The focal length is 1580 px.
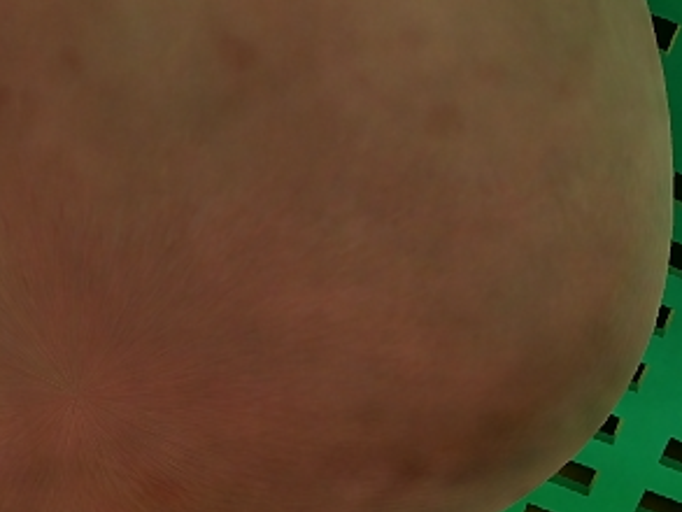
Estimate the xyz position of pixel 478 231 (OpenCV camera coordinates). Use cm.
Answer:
(0.9, -0.2, 10.5)

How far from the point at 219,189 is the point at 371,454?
2.2 centimetres

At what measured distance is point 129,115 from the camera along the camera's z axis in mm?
100

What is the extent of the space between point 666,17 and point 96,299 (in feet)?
0.288

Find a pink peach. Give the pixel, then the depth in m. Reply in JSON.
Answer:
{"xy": [115, 40], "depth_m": 0.100}

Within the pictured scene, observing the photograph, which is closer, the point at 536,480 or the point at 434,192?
the point at 434,192

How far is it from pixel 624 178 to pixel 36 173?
0.141ft

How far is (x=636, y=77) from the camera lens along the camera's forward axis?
4.72 inches

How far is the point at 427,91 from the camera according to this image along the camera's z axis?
10.4 cm

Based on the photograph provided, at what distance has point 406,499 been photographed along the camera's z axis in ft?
0.381

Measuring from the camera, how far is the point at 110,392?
0.338 ft

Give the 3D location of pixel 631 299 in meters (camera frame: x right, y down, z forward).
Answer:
(0.022, 0.003, 0.119)

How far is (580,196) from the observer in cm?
11.1

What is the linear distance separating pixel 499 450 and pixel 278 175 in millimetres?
29

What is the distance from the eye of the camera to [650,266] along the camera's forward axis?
0.399ft

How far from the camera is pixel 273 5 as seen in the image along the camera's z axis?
0.333 ft
